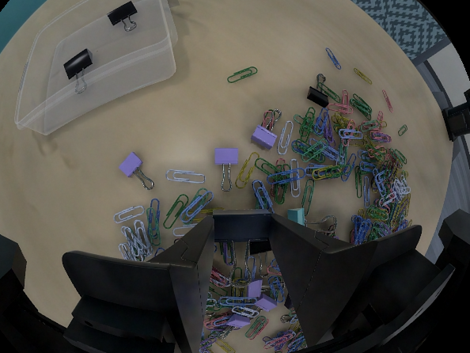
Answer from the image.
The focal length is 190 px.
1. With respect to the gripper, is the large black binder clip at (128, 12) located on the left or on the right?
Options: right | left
left
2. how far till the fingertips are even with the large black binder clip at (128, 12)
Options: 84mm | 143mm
84mm
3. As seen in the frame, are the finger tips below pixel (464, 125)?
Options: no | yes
yes
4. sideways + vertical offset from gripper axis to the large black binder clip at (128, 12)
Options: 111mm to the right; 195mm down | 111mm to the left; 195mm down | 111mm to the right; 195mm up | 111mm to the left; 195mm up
111mm to the left; 195mm up
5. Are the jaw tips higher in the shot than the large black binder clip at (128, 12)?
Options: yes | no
no
